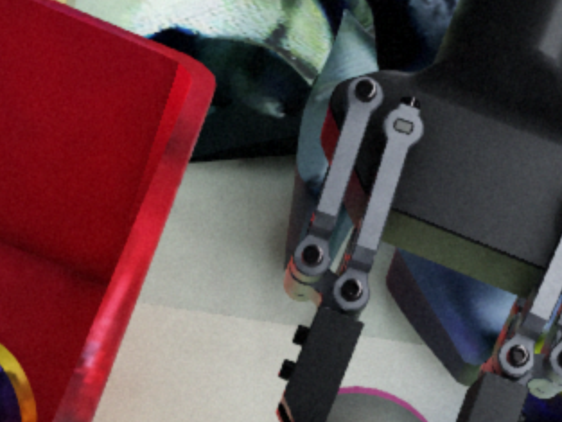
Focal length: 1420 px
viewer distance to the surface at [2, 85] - 783 mm.
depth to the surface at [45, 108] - 781 mm.
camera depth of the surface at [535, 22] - 377 mm.
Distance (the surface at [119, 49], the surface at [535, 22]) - 413 mm.
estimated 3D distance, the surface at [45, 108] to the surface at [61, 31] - 44 mm.
